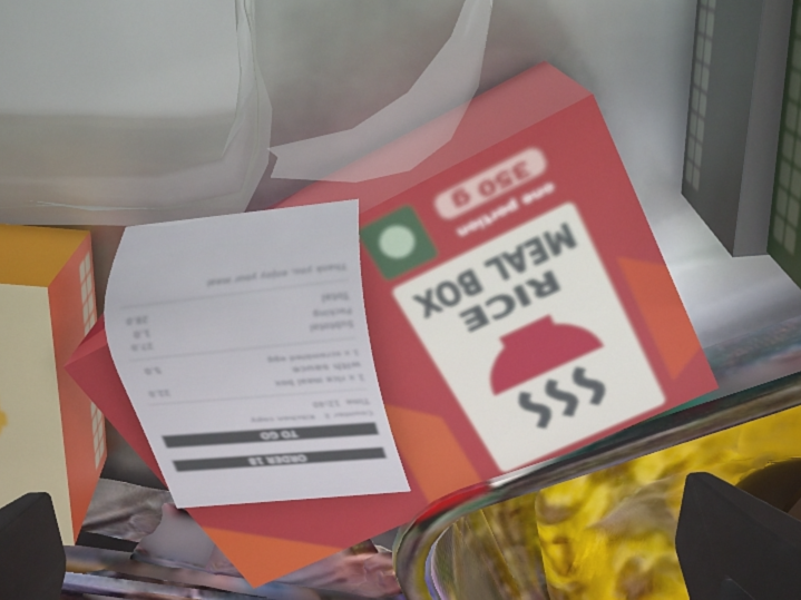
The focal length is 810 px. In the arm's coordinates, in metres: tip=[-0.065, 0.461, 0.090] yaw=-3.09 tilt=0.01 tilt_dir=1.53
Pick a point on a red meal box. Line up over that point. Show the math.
Red meal box: pixel (448, 355)
Going straight down, the gripper lands at: (368, 143)
Gap right in the picture ≈ 0.023 m
Gap up in the picture ≈ -0.050 m
Picture right, in the arm's axes = (cos(yaw), sin(yaw)) = (cos(-3.09), sin(-3.09)) = (-0.999, -0.052)
Picture up, in the arm's axes = (-sin(yaw), cos(yaw)) = (0.052, -0.999)
Move = gap right * picture right + gap up * picture up = 0.023 * (-0.999, -0.052) + (-0.050) * (0.052, -0.999) = (-0.026, 0.049) m
Target = tip + move = (-0.065, 0.461) + (-0.026, 0.049) = (-0.091, 0.510) m
Distance to move = sqrt((-0.026)^2 + 0.049^2) = 0.055 m
Already lined up (within 0.02 m)? 0.055 >= 0.02, so no
